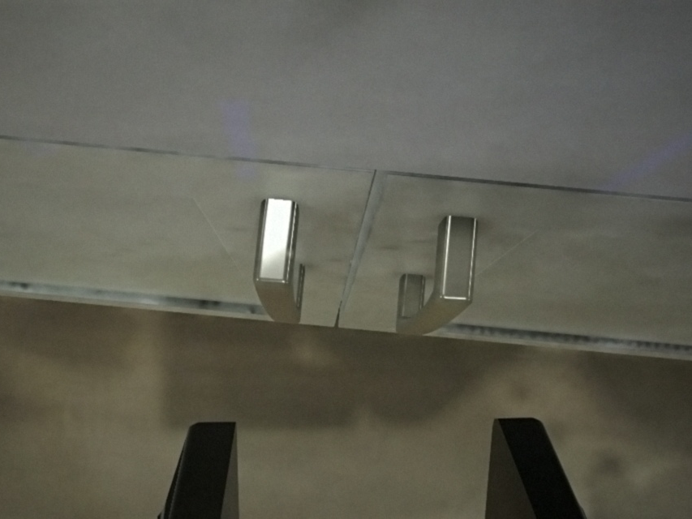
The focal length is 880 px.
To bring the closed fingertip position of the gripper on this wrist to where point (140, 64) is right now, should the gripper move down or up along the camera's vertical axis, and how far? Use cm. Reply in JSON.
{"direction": "up", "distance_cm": 7.2}

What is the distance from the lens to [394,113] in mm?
194

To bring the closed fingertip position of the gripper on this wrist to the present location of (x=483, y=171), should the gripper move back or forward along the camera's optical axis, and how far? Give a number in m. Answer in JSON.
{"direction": "forward", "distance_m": 0.100}

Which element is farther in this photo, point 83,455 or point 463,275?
point 83,455

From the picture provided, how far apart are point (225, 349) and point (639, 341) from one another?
40.8cm

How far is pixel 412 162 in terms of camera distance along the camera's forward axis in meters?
0.233

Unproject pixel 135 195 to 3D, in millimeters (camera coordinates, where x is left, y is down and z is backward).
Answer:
(84, -25, -350)

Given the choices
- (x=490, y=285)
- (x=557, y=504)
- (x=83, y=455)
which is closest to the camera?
(x=557, y=504)

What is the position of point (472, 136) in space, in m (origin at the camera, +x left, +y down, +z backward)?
(-0.029, -0.029, -0.206)

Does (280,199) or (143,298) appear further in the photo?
(143,298)

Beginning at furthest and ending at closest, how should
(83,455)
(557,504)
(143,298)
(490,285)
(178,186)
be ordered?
(83,455) > (143,298) > (490,285) > (178,186) > (557,504)

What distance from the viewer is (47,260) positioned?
59.0 cm

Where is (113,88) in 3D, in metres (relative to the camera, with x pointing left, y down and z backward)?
(0.051, -0.038, -0.194)

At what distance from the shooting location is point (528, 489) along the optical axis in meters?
0.112

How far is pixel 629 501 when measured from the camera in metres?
0.909

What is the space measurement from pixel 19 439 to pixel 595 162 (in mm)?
814

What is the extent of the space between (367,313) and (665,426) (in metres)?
0.427

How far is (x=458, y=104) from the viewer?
7.27 inches

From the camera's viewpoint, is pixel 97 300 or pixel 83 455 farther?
pixel 83 455

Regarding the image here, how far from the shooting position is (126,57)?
0.174 metres

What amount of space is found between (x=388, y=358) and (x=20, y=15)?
2.578 feet

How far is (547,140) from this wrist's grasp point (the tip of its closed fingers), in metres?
0.101

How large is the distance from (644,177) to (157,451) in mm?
757

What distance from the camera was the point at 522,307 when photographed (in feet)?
2.003

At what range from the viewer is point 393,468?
2.973 ft

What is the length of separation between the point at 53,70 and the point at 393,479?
0.774 meters

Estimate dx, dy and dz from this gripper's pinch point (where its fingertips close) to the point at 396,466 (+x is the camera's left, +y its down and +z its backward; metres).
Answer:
(-0.049, 0.180, -0.771)
